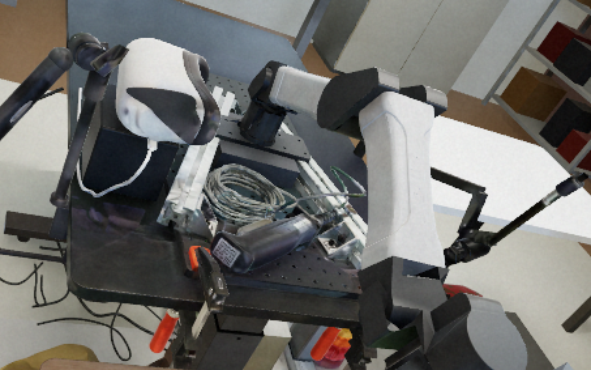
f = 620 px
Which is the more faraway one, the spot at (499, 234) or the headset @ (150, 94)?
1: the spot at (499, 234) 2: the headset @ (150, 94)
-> 1
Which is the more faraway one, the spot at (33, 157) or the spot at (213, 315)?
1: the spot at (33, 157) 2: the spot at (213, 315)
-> 1
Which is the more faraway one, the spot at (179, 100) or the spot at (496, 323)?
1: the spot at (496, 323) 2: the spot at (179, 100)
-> 2
